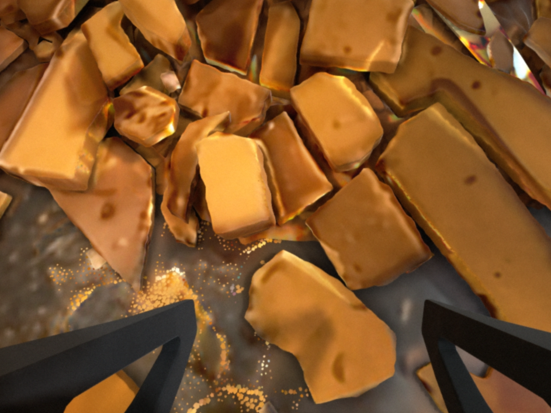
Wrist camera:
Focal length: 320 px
What's the distance to the small golden-brown block @ [360, 132] from the camera position (m)? -> 0.158 m
Let me know the depth of the point at [4, 328]. (Unit: m) -> 0.179 m
In three-dimensional space, how far apart are the orange-brown square slab @ [394, 244] and the point at [536, 13] (m)? -> 0.203 m
camera to the orange-brown square slab @ [394, 244] distance pls
(Unit: m) -> 0.142 m
If you measured from the camera, would the point at [536, 13] or the point at [480, 64] be closer? -> The point at [480, 64]
From where the camera stands, is the point at [539, 125] or the point at [26, 321] closer? -> The point at [539, 125]
